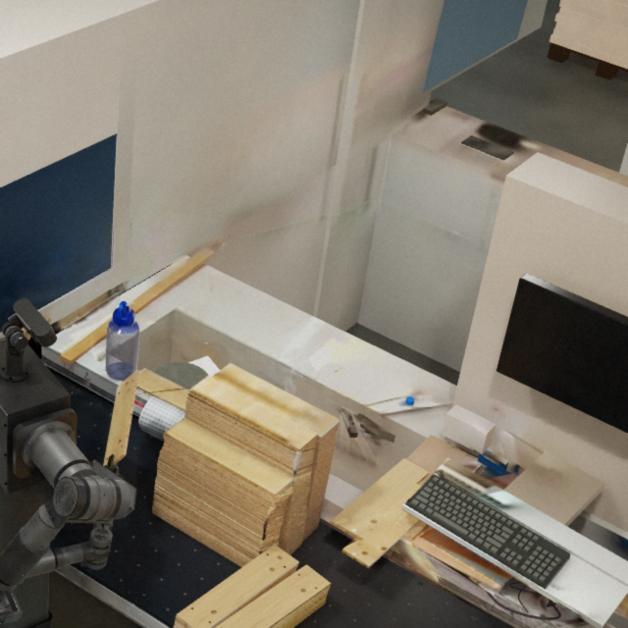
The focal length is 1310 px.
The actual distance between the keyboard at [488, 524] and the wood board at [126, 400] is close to 1.09 meters.
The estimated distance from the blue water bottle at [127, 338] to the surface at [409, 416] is 0.93 meters.
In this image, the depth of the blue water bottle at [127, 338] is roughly 4.05 meters.
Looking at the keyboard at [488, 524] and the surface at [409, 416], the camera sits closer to the keyboard at [488, 524].
